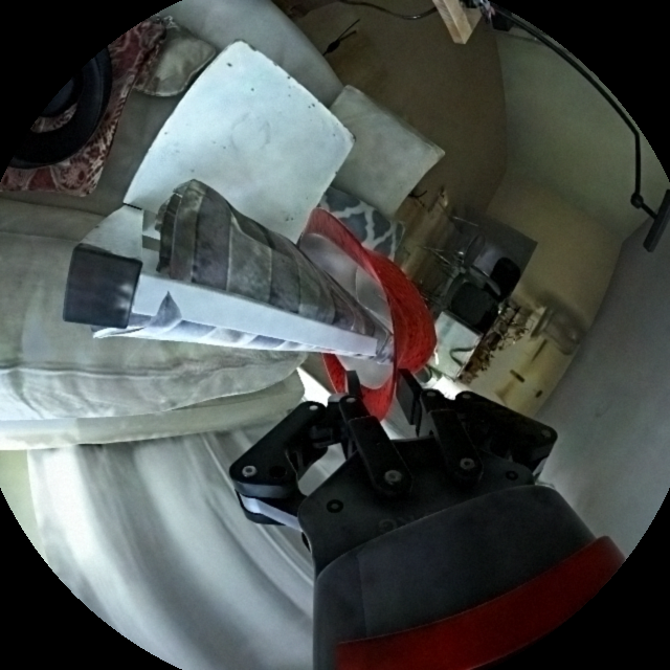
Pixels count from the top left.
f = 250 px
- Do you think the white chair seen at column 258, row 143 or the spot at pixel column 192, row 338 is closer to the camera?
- The spot at pixel column 192, row 338
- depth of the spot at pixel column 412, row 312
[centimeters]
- ~20.6 cm
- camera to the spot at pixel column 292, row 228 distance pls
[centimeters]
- ~36.9 cm
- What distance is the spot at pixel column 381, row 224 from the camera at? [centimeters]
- ~55.6 cm
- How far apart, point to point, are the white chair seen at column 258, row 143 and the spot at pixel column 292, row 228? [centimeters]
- ~14.5 cm
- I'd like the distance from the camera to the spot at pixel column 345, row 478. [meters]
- ~0.074 m
